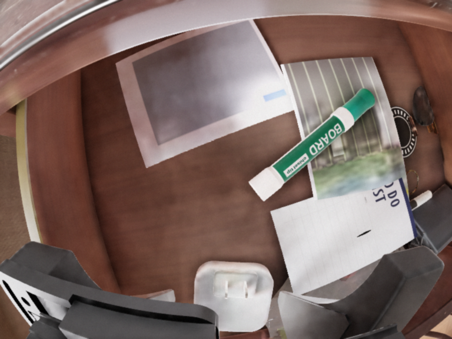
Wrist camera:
### How much do the fingers need to go left or right to get in line with the green white marker at (339, 125)? Reply in plain English.
I need to move sideways to line up with the green white marker at (339, 125), and the move is 82 mm to the right.

### How far in front of the tool tip does the grey paper at (244, 80) sit along the gripper's axis, ignoring sideways offset? Reply in plain English.
Along where the gripper points, the separation between its tips and the grey paper at (244, 80) is 75 mm.

### Looking at the wrist feed, should the fingers be moved up or down to point at the surface at (333, 179)? Reply in plain English.
In the camera picture, the jaws need to travel toward the surface at (333, 179) by going up.

### sideways move needed to align with the surface at (333, 179)? Reply in plain English.
With respect to the gripper tips, the lateral displacement of the surface at (333, 179) is 83 mm to the right.

